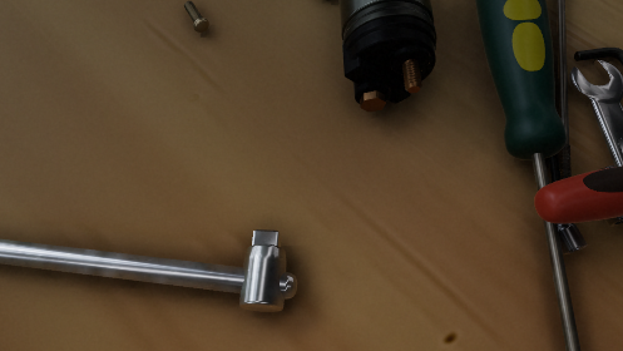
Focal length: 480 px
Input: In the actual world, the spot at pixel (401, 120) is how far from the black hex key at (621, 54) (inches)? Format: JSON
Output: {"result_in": 4.6}
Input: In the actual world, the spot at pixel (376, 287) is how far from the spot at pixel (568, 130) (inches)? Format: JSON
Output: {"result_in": 4.7}
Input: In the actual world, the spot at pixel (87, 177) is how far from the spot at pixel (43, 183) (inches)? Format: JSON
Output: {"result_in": 0.9}
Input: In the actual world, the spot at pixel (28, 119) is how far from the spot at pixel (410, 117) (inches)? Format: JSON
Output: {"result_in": 7.9}
